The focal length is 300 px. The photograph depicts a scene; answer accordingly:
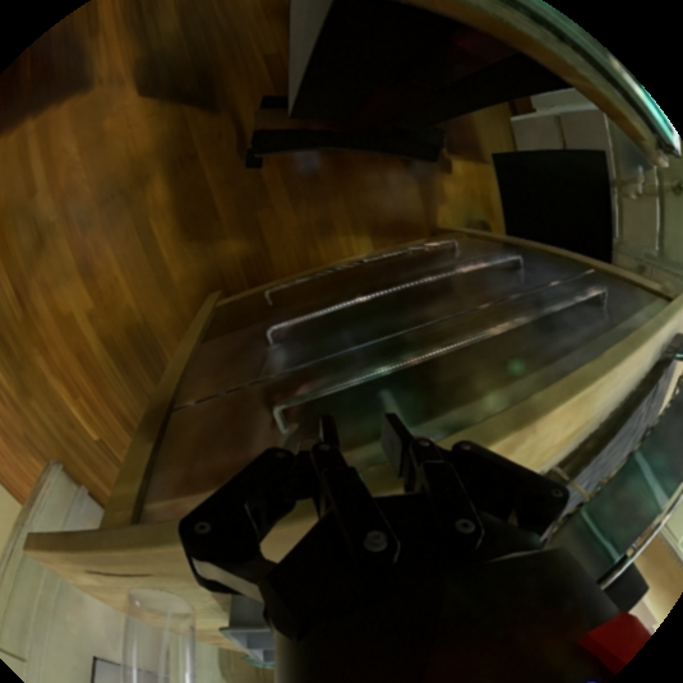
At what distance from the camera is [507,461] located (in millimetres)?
103

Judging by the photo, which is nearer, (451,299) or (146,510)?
(146,510)

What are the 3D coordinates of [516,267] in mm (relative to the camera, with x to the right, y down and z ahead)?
(359, -156, 526)

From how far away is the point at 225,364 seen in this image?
437mm

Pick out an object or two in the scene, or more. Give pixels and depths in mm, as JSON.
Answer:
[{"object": "drawer", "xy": [342, 317], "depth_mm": 485}, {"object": "clear pump bottle", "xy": [151, 631], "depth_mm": 116}, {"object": "gray dish rack", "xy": [618, 502], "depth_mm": 133}]

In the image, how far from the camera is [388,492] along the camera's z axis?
0.496 ft

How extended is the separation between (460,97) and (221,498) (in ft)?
2.444

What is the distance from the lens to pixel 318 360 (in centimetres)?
38.1

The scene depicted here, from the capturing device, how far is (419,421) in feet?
0.808

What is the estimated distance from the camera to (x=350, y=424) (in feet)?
0.865

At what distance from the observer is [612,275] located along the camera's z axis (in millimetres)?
413

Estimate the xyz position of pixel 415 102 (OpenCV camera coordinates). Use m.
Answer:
(0.166, -0.503, 0.473)

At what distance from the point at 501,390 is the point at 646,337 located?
186mm

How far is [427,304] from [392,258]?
14.85 inches

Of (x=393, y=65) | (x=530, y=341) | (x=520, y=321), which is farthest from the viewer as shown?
(x=393, y=65)

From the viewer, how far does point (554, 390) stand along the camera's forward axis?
0.595ft

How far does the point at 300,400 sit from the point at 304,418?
37mm

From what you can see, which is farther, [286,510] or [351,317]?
[351,317]
